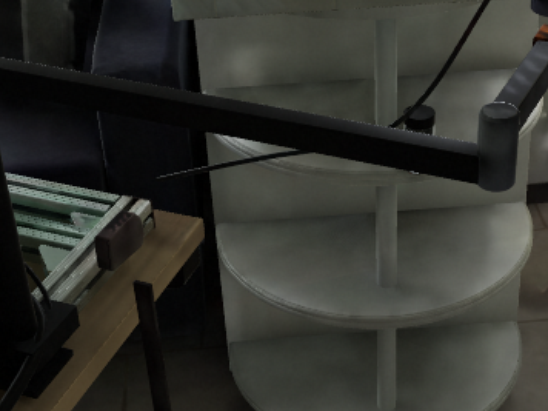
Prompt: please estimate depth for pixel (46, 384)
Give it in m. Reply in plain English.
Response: That's 1.15 meters.

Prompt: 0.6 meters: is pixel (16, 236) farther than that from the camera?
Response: Yes

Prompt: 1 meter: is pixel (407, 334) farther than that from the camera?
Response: Yes

